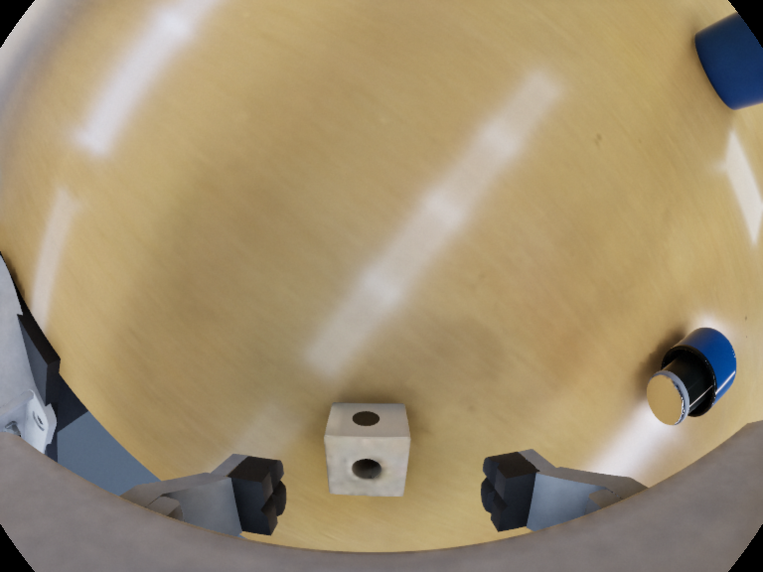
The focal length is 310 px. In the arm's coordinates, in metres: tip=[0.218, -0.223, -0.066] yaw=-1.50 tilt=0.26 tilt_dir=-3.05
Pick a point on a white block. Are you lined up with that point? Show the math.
White block: at (358, 470)
Where the gripper would land: (382, 444)
Gap right in the image: about -0.009 m
Gap up in the image: about -0.016 m
Image right, in the arm's axes = (cos(yaw), sin(yaw)) = (cos(-1.50), sin(-1.50)) = (0.071, -0.997)
Image up, in the arm's axes = (-sin(yaw), cos(yaw)) = (0.997, 0.071)
Move = gap right * image right + gap up * image up = -0.009 * (0.071, -0.997) + (-0.016) * (0.997, 0.071) = (-0.017, 0.008) m
Target = tip + move = (0.218, -0.223) + (-0.017, 0.008) = (0.201, -0.215) m
Distance to move = sqrt((-0.017)^2 + 0.008^2) = 0.019 m
Lined up (within 0.02 m)? 0.019 < 0.02, so yes
